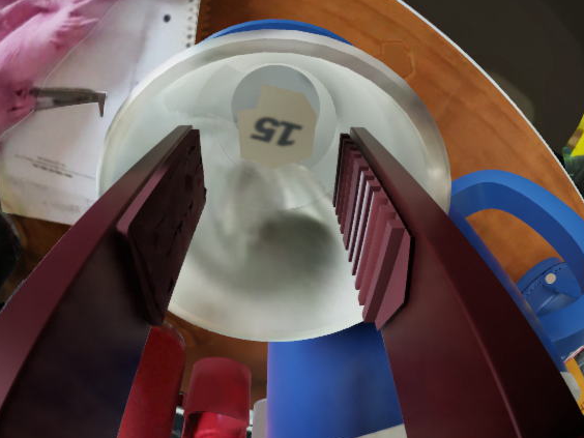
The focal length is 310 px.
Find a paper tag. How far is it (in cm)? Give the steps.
Pixel: (261, 129)
Endpoints: (238, 123), (314, 132)
Size in pixels = sqrt((314 - 238)^2 + (132 - 123)^2) = 77 px
Physical size ≈ 2.8 cm
Depth = focal length * physical size / size in pixels = 310 * 2.8 / 77 = 11.3 cm
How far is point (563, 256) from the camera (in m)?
0.113
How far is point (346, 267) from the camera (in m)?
0.081
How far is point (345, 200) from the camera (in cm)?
6.8
